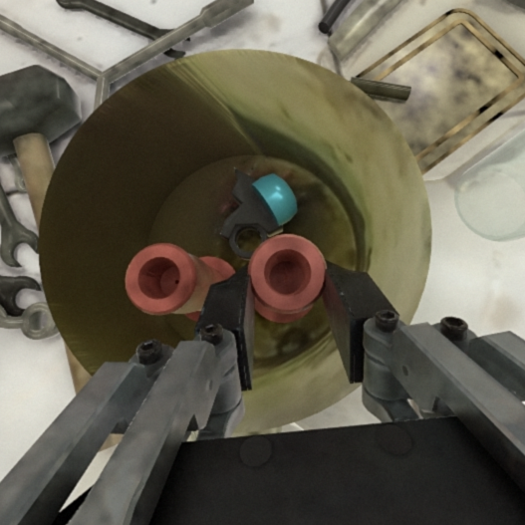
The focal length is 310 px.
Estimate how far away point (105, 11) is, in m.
0.25
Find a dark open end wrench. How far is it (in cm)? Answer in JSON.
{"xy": [130, 22], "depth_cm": 25.0}
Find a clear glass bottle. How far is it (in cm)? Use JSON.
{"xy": [504, 187], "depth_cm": 17.0}
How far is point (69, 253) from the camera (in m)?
0.14
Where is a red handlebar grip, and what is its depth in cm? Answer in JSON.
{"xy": [288, 272], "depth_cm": 13.2}
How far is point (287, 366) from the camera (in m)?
0.17
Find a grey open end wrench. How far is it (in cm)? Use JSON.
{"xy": [6, 252], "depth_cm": 21.7}
